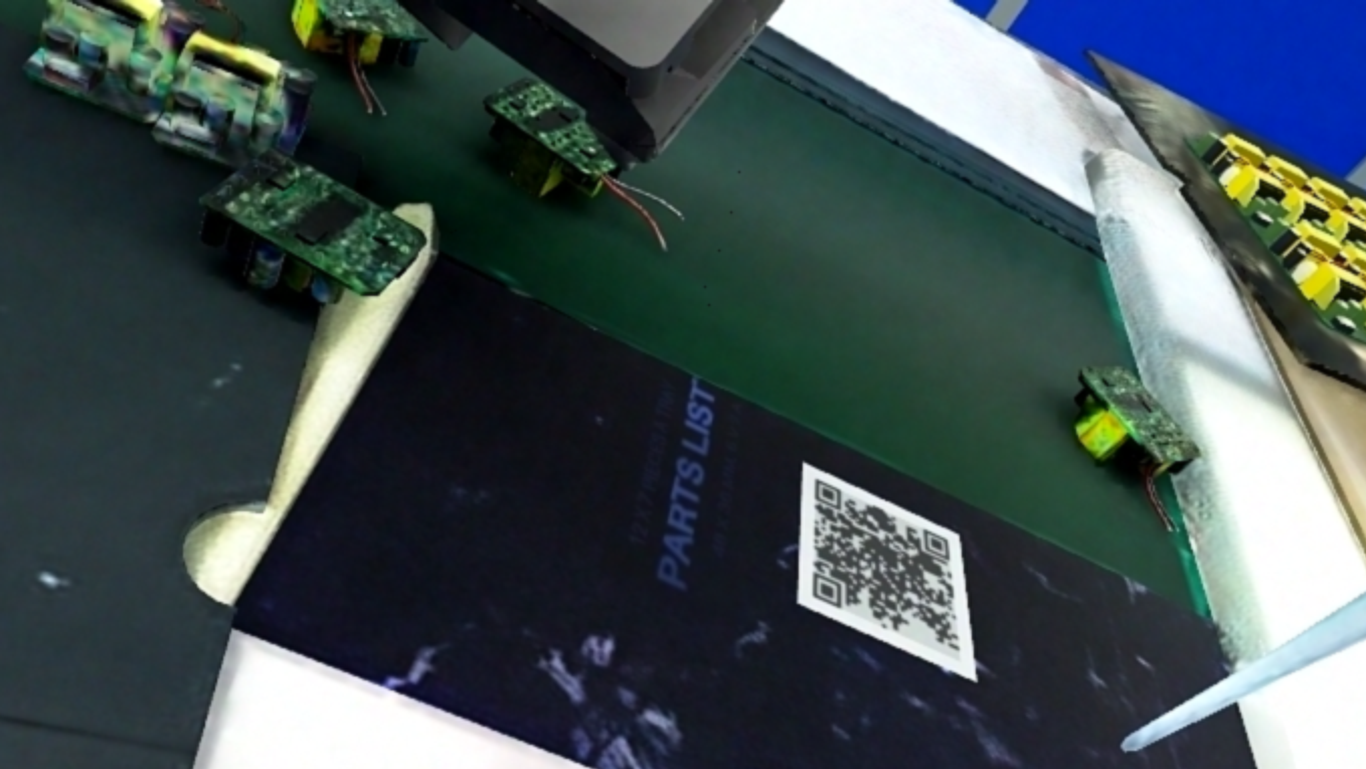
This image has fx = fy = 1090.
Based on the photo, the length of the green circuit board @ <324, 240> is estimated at 48 millimeters.
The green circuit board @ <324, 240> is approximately 31 millimeters in width.
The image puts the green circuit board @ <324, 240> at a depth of 274 millimeters.
